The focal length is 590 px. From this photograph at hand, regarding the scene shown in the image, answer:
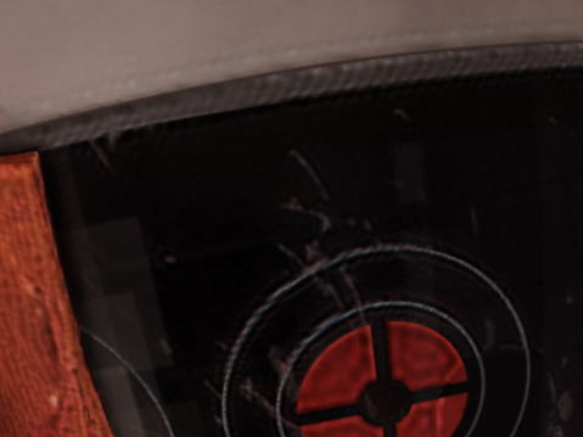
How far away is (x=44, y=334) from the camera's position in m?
0.14

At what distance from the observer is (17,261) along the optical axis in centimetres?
13.2

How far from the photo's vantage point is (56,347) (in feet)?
0.45

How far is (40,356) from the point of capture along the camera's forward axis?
137 millimetres

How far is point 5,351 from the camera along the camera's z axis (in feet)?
0.45
